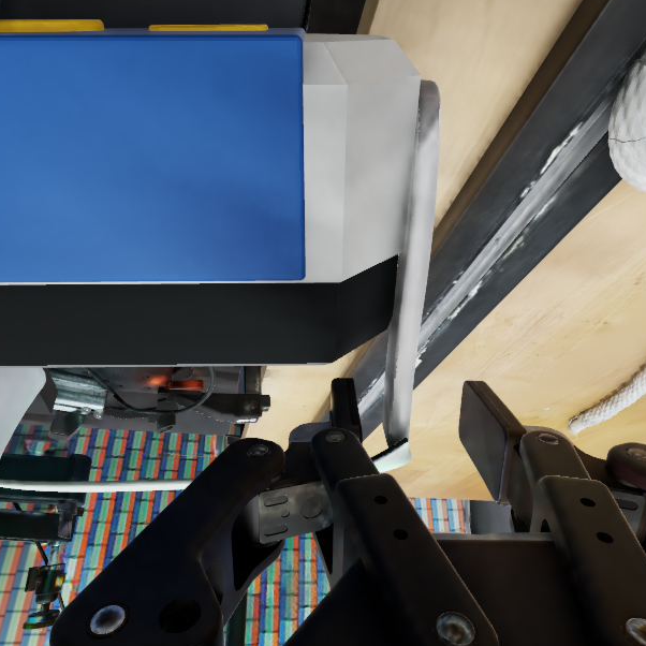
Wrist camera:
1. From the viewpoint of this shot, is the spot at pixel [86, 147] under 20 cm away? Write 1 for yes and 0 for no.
1
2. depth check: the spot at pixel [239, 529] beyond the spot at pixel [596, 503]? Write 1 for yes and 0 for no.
1
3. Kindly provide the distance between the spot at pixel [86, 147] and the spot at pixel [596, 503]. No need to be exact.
14 cm
